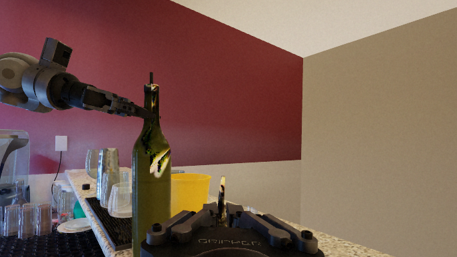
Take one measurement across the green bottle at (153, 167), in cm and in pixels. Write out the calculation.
Physical span ≈ 6.6 cm
Endpoints: (131, 167), (171, 167)
Apparent span = 171 − 131 = 40 px
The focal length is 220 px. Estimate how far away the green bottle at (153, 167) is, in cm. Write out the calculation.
Depth = focal length × physical span / apparent span = 220 × 6.6 / 40 = 36.3 cm
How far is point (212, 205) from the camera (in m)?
0.188
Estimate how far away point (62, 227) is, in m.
1.154
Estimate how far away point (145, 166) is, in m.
0.358
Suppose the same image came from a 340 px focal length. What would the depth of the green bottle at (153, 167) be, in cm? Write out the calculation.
Depth = focal length × physical span / apparent span = 340 × 6.6 / 40 = 56.1 cm
